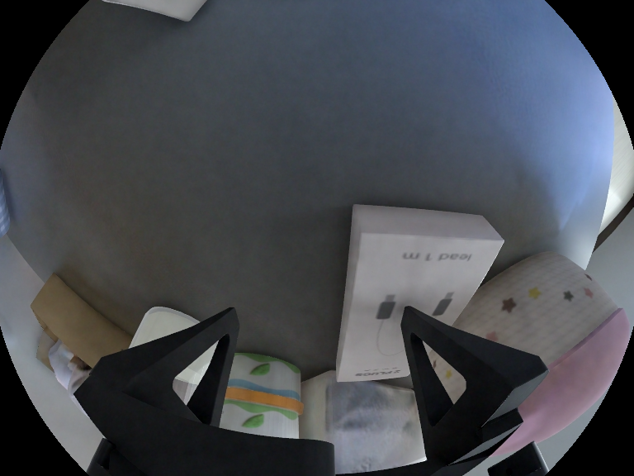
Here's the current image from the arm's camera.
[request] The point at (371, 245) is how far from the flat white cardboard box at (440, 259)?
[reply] 3.4 cm
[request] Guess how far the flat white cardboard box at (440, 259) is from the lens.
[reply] 9.0 cm
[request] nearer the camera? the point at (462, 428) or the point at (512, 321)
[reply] the point at (462, 428)
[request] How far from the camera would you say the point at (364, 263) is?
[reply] 9.1 cm
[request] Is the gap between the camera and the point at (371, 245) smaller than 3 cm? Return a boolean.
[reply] false
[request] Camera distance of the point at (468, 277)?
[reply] 9.7 cm
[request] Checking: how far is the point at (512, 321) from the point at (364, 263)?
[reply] 10.9 cm
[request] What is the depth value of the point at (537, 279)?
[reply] 10.0 cm
